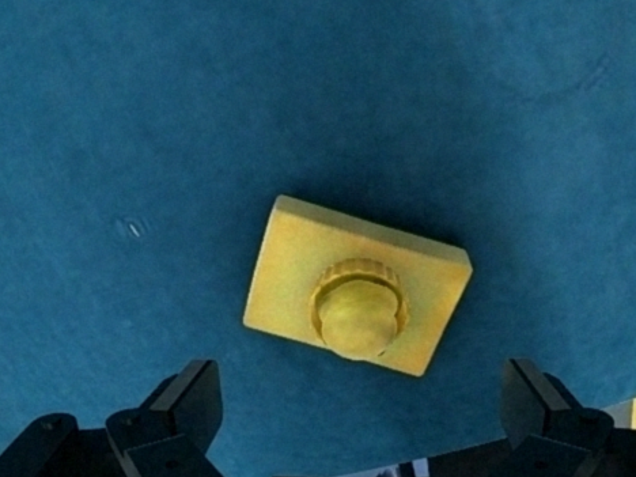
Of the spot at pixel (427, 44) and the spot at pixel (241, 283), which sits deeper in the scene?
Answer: the spot at pixel (241, 283)
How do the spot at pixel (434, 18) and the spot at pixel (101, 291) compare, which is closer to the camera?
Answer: the spot at pixel (434, 18)
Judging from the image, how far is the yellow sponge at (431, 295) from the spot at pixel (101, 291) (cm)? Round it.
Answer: 19 centimetres
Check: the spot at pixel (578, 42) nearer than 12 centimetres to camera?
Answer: no
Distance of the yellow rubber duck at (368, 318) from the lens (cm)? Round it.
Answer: 20 centimetres
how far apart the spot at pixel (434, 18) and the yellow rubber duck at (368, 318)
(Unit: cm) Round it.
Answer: 13 centimetres
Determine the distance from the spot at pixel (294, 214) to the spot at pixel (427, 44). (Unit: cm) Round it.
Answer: 10 centimetres
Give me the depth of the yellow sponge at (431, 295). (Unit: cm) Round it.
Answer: 23 centimetres
